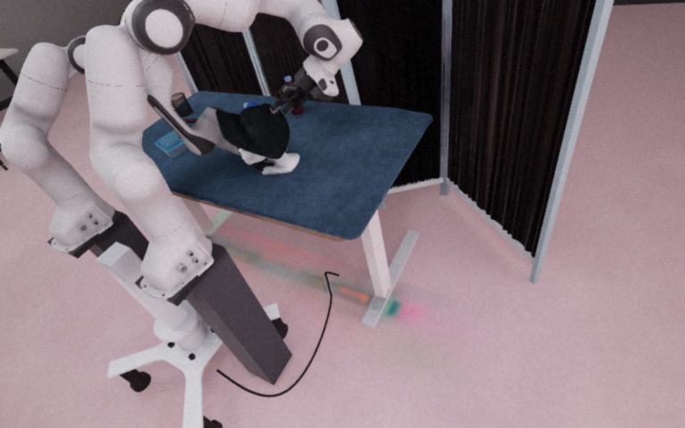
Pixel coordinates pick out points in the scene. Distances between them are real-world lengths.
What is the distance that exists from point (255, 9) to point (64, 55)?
0.625 metres

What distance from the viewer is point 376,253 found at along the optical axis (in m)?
1.501

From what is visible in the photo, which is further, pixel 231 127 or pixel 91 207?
pixel 91 207

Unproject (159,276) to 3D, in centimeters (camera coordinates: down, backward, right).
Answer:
(16.6, -99.1, -48.5)

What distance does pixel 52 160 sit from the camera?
1.117m

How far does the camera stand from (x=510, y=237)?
5.502ft

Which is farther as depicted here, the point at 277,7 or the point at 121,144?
the point at 277,7

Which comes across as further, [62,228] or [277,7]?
[62,228]

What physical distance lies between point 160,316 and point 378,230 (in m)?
0.852

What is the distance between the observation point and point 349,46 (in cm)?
102.3

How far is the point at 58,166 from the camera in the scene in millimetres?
1151

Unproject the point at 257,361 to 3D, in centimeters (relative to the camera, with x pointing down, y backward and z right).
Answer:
(55.3, -140.4, -31.9)

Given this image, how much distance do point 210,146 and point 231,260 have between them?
414 millimetres

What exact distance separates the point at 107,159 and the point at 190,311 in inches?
31.41

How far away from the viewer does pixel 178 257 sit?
3.308 feet

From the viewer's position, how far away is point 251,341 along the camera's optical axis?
135.1 centimetres

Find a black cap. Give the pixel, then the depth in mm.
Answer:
(269, 127), 1170 mm

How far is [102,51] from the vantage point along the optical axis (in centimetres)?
73.8
